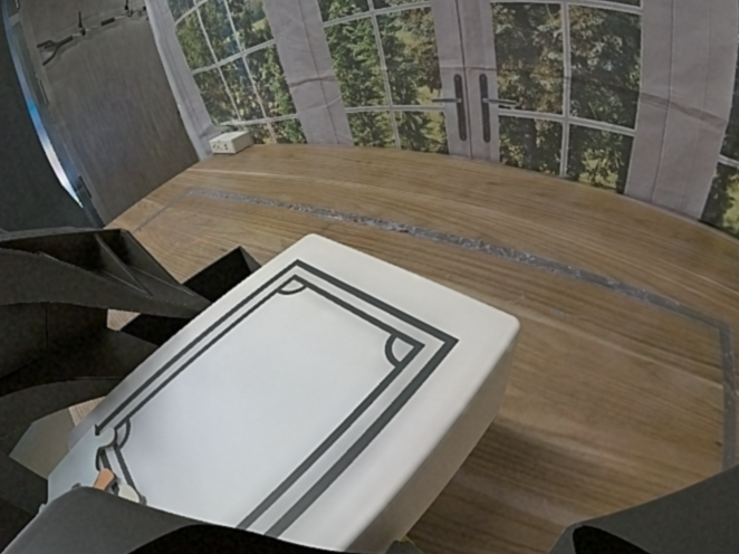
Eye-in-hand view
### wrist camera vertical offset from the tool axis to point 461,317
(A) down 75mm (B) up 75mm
B

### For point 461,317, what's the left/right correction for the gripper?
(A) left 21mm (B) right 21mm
B

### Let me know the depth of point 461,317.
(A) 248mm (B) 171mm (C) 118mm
C

